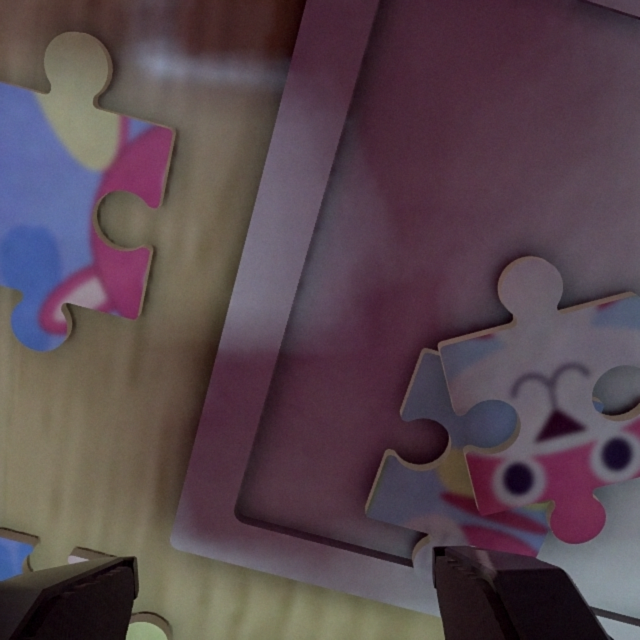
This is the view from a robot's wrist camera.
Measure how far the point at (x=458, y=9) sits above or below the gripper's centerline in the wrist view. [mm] up: 76
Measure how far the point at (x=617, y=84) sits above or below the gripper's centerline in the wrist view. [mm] up: 67
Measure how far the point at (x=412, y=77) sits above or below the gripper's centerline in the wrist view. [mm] up: 68
